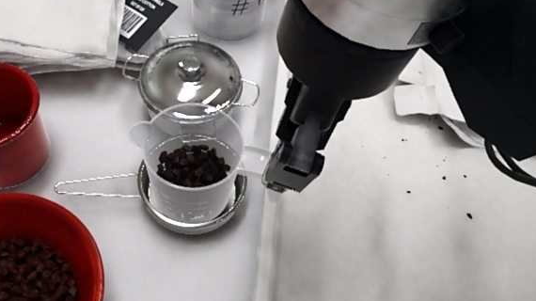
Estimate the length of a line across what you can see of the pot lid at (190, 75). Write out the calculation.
Physical span ≈ 9.6 cm
Endpoints: (140, 75), (240, 75)
Apparent span = 240 − 140 = 100 px
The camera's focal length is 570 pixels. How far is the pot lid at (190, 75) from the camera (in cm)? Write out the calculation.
Distance from the camera = focal length × physical span ÷ apparent span = 570 × 9.6 ÷ 100 = 54.7 cm
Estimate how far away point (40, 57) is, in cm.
53.7
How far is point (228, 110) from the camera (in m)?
0.535
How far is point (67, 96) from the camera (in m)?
0.581
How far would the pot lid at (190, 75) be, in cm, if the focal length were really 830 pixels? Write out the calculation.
Distance from the camera = focal length × physical span ÷ apparent span = 830 × 9.6 ÷ 100 = 79.7 cm
